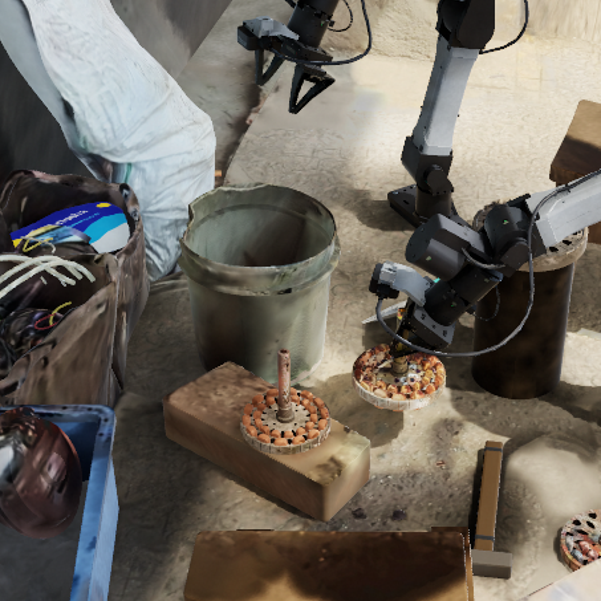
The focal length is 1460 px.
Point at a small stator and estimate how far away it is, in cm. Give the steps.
Pixel: (394, 385)
Endpoints: (353, 369), (442, 390)
Span in pixels = √((442 - 353)² + (390 - 369)²) = 91 px
Actual span ≈ 13.2 cm
Depth = focal length × actual span / span in pixels = 1460 × 13.2 / 91 = 211.8 cm
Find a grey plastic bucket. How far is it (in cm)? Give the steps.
Pixel: (254, 300)
Endpoints: (180, 268), (329, 292)
Span in pixels = √((329 - 180)² + (292 - 268)²) = 151 px
Actual span ≈ 21.9 cm
Depth = focal length × actual span / span in pixels = 1460 × 21.9 / 151 = 211.7 cm
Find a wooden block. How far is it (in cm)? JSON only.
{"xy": [297, 483], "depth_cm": 197.3}
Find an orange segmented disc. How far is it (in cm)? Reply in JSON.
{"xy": [268, 427], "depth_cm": 199.6}
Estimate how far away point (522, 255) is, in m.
1.894
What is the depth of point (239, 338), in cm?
212.4
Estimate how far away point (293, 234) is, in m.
2.240
